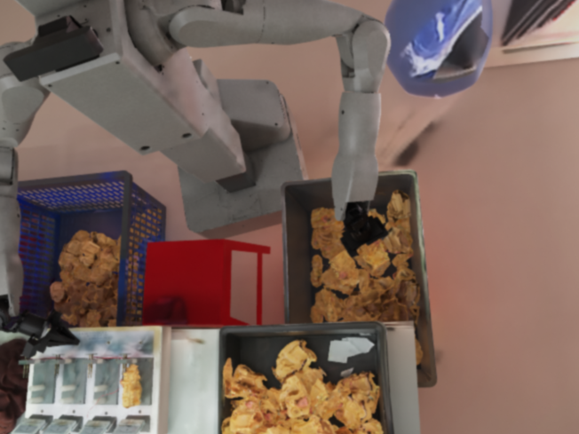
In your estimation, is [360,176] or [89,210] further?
[89,210]

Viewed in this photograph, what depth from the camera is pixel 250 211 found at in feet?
6.625

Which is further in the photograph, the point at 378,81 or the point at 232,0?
the point at 378,81

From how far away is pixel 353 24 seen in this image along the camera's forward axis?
1.224 meters

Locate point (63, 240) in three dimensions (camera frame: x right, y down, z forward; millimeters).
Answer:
(-1073, 109, 2439)

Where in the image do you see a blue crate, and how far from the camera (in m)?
(100, 223), 2.416 m

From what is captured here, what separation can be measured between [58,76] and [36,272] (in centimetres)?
164.6

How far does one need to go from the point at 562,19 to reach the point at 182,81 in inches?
60.48

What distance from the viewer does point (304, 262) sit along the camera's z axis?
166.9 centimetres

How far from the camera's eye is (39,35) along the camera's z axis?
93.8 cm

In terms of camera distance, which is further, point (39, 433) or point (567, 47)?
point (567, 47)

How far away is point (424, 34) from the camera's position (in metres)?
1.924

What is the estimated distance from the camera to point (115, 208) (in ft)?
7.799

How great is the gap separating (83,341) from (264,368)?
51.5cm

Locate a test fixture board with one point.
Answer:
(51, 390)

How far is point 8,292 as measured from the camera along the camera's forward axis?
135.9cm

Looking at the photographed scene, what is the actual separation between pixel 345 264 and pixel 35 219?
1.588 meters

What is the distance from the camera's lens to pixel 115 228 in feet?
7.849

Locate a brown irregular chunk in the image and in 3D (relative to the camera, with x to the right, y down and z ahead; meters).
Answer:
[365, 297], at (0.226, 0.240, 1.549)

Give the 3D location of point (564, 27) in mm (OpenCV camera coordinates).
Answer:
(1046, -721, 1991)

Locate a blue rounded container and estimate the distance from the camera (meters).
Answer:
[429,51], 1.928 meters
